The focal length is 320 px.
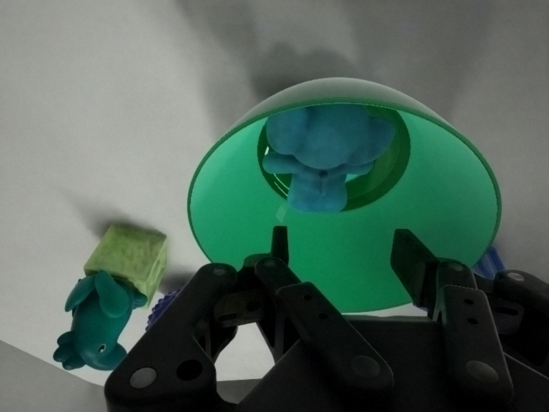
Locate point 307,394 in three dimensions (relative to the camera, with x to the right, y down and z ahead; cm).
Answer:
(0.7, 4.1, 7.0)

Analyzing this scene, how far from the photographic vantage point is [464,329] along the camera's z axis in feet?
0.266

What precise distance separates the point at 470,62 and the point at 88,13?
8.57 inches

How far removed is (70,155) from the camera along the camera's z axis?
260 millimetres

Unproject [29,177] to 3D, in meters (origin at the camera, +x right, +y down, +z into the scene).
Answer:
(-0.216, -0.025, 0.284)

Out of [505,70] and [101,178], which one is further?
[101,178]

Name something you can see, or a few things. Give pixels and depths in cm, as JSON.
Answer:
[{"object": "blue toy", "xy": [337, 145], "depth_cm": 17.6}, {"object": "dark teal toy", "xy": [96, 307], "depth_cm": 25.7}]

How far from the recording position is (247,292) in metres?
0.114

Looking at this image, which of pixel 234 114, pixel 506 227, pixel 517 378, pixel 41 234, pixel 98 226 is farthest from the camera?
pixel 41 234

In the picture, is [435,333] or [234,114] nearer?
[435,333]

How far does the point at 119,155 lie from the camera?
254 mm

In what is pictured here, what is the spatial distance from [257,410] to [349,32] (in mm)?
181

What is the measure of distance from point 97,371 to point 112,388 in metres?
0.722

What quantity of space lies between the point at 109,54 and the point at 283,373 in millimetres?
210

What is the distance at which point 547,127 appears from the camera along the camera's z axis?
19.9 centimetres

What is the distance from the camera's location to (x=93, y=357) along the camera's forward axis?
248mm

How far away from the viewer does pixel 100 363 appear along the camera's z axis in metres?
0.253

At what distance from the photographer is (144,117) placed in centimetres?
22.8
